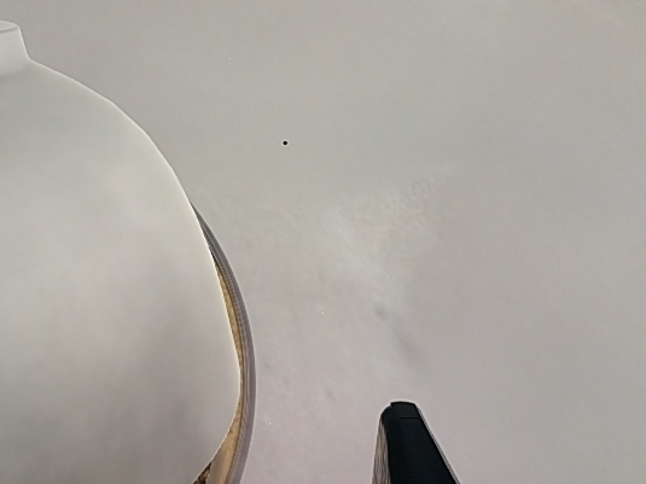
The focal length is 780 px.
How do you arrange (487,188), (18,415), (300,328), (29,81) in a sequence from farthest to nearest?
(487,188)
(300,328)
(29,81)
(18,415)

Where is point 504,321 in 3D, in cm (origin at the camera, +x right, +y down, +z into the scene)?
(6.7, 3.0, 29.2)

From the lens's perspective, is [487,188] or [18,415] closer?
[18,415]

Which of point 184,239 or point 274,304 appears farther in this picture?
point 274,304

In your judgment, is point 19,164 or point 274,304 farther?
point 274,304

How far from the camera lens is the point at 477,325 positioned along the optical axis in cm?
28.6

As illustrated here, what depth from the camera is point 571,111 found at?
0.386 metres

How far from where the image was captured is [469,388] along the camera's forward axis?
0.269m

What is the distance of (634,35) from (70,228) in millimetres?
433

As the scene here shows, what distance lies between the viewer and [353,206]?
0.295 meters

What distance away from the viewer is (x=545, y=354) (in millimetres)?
291

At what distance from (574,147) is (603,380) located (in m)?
0.122

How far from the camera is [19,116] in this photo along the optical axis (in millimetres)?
92

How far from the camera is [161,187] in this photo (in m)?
0.108

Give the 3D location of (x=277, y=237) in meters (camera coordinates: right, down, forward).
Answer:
(-0.016, -0.002, 0.273)

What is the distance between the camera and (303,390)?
9.57 inches

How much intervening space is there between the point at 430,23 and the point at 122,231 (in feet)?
1.038

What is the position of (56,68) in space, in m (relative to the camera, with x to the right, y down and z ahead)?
(-0.096, -0.063, 0.277)

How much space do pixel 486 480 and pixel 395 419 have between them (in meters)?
0.150

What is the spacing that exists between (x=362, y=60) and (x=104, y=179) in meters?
0.265

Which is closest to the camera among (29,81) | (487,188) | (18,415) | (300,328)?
(18,415)

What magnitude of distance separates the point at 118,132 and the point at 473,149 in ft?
0.833

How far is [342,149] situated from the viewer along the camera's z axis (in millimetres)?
311
